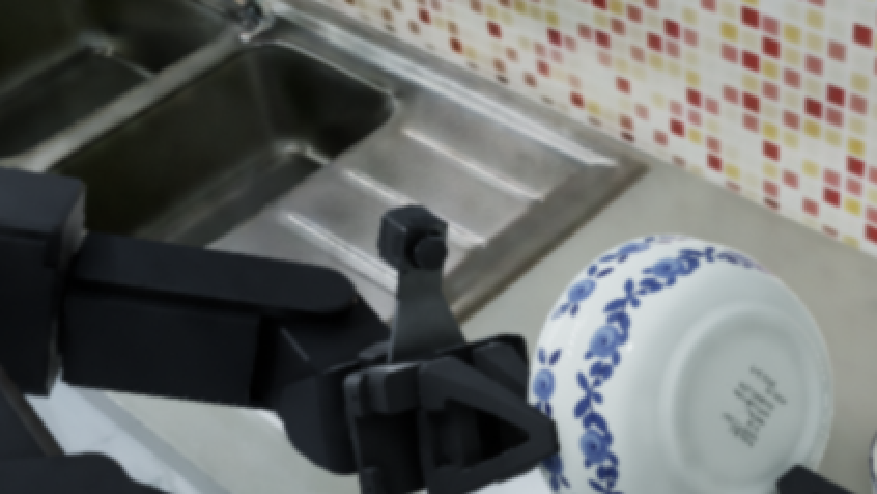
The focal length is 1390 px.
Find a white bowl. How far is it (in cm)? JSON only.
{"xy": [693, 353], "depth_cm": 60.1}
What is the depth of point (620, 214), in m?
1.484
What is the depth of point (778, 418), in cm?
63.2
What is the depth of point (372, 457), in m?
0.669
